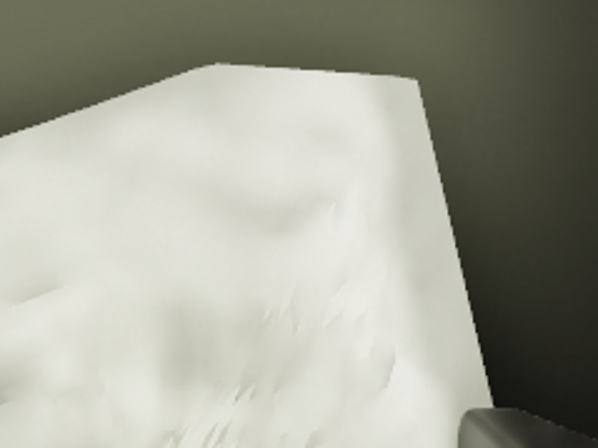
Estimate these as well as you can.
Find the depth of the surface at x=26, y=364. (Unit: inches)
3.6 inches.
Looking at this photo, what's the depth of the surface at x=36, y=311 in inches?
Around 3.7 inches.
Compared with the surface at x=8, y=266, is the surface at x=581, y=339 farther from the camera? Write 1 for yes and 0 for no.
1
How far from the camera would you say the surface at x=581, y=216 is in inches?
About 4.8 inches.
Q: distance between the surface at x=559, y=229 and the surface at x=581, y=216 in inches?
Just about 0.1 inches.
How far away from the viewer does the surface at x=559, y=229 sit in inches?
Somewhere near 4.8 inches.
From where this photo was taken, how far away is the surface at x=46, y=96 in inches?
Its depth is about 4.7 inches.
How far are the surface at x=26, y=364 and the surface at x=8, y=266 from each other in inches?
Around 0.3 inches, point to point.
